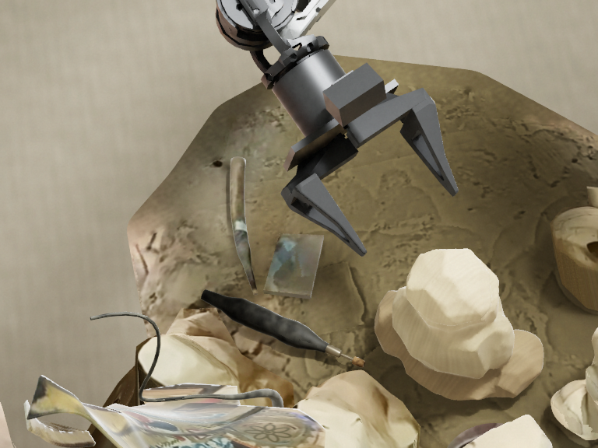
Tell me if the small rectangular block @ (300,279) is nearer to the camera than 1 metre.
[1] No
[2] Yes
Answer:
1
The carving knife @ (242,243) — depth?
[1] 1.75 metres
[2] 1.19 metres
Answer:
1
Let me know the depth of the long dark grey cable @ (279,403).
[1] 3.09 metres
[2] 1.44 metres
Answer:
2
